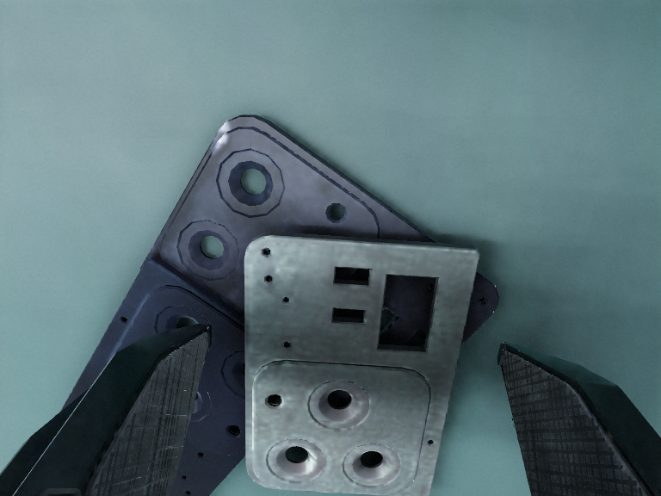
### What is the distance between the camera and the spot at pixel [501, 383] (centimetres)? Number only.
11.8

### What is the distance between the camera and the silver-grey metal plate at [412, 431] (centimetres)? Number only.
11.8

### What is the distance between the camera and the spot at pixel [156, 477] (centimetres)? Number only.
7.4

### What is the distance between the camera and the spot at pixel [588, 102] (centimetres)? Number only.
9.3

